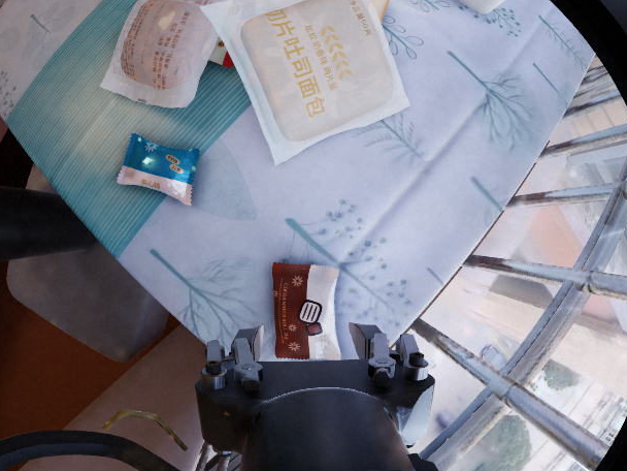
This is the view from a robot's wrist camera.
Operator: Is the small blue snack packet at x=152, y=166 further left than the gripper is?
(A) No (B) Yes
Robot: (B)
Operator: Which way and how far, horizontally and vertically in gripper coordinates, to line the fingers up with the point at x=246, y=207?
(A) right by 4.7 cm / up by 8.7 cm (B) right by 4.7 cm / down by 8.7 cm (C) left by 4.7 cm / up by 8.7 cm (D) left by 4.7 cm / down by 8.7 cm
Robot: (C)
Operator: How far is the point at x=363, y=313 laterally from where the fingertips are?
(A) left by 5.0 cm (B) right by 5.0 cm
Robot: (B)
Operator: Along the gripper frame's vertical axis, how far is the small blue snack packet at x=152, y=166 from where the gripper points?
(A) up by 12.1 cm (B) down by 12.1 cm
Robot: (A)
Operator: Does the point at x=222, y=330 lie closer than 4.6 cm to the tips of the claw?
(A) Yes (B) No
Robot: (B)
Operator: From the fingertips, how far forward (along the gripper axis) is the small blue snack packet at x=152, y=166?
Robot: 2.0 cm
